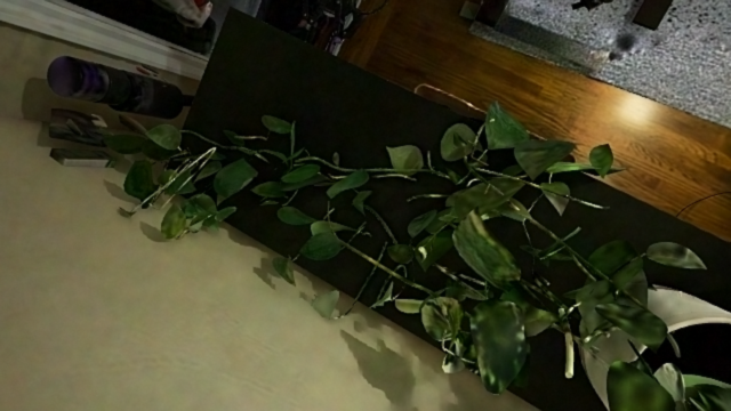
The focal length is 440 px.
Question: What's the distance from my viewpoint to the purple cylinder at <86, 78>? In inches, please. Round it. Write numbers in words.
Answer: Thirty-three inches

Question: What's the distance from my viewpoint to the spot at pixel <214, 71>? In inches, please. Round it. Write numbers in words.
Answer: Thirty-four inches

Question: What's the distance from my viewpoint to the spot at pixel <216, 252>? In inches, please. Round it. Write numbers in words.
Answer: Thirty-one inches

Question: What's the distance from my viewpoint to the spot at pixel <521, 22>? In inches, please. Round it. Write numbers in words.
Answer: Eighty-one inches

